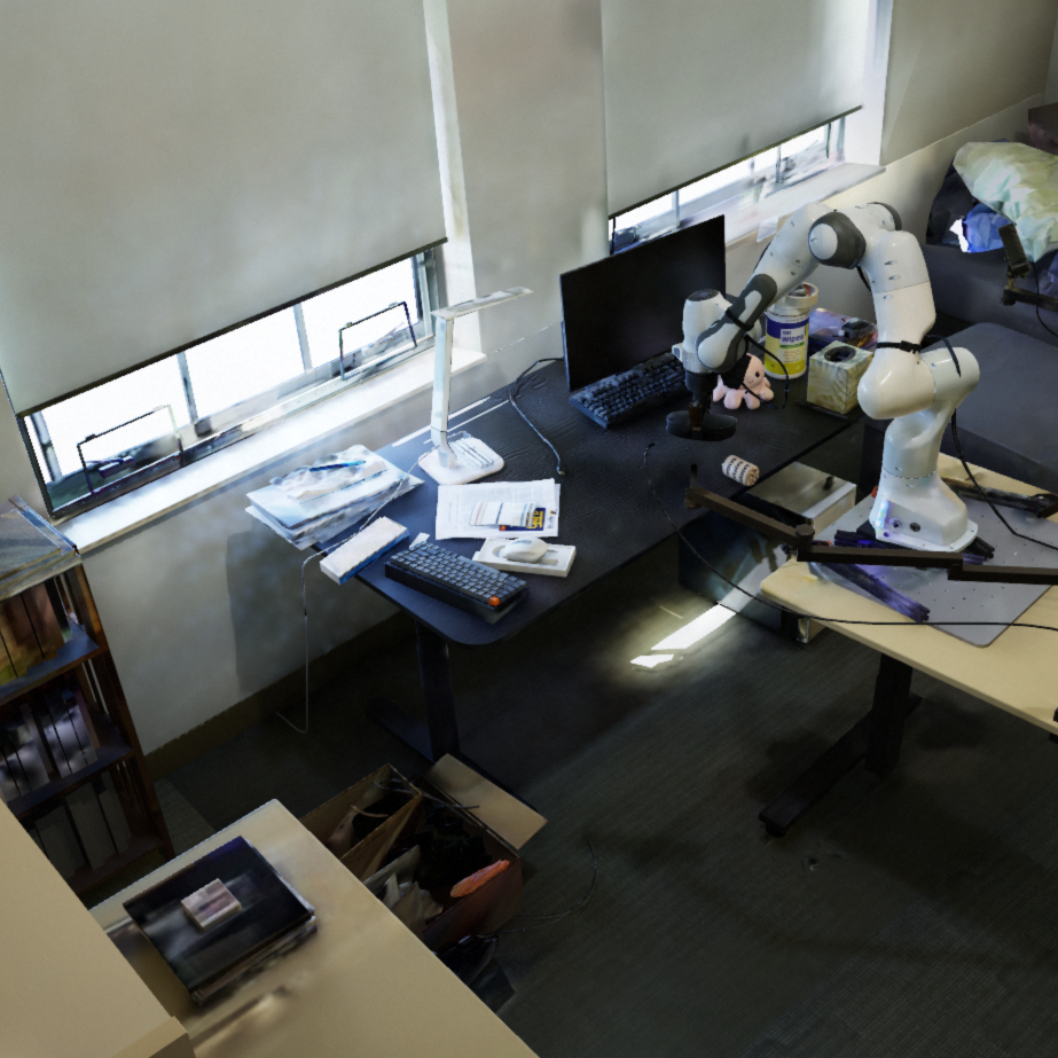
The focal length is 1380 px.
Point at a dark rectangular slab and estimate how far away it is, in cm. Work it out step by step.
Pixel: (190, 956)
Edges: (156, 948), (274, 874)
Span in pixels = sqrt((274 - 156)^2 + (948 - 874)^2) = 139 px
Real span ≈ 22.2 cm
Depth = focal length * real span / span in pixels = 1380 * 22.2 / 139 = 220.4 cm
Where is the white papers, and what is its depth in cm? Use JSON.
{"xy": [455, 503], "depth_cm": 329.2}
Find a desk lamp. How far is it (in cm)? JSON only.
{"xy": [438, 463], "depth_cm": 342.6}
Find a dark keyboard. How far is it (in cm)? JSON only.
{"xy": [467, 587], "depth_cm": 294.3}
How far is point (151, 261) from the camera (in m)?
3.096
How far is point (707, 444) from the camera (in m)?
3.415
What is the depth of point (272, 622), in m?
3.708
